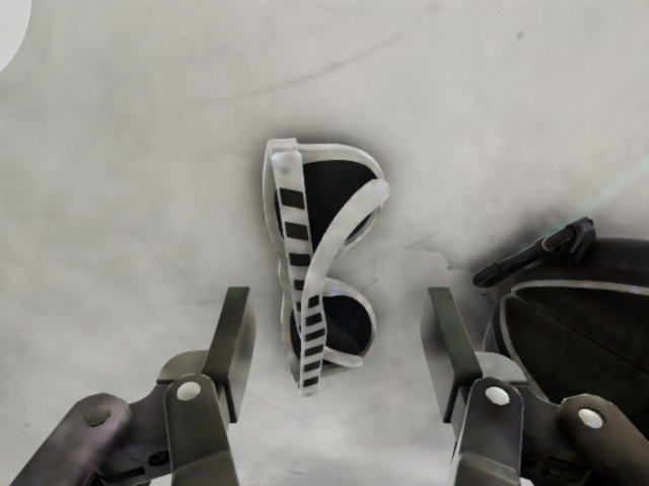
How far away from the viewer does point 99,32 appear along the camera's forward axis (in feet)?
0.373

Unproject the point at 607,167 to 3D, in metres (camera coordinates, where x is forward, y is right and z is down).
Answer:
(0.158, 0.111, -0.030)

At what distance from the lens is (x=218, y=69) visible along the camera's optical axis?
0.401 ft

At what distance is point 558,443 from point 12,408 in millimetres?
236

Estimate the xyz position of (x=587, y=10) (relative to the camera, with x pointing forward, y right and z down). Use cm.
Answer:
(12.4, 8.1, -7.2)

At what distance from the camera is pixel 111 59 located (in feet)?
0.386

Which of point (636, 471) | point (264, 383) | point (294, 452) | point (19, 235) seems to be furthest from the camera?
point (294, 452)

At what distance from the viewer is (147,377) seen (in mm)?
197

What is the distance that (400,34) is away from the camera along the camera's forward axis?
12.2 centimetres

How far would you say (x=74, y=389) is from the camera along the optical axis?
196mm

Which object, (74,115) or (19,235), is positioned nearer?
(74,115)

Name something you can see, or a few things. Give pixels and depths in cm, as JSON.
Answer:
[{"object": "white sunglasses", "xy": [300, 177], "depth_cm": 12.0}]

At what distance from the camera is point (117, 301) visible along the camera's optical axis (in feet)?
0.553

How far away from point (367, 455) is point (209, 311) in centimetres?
15.9

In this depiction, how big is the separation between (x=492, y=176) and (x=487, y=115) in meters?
0.025

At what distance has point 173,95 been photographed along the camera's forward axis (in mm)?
125

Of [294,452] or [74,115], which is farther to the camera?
[294,452]

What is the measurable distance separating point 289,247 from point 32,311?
116mm
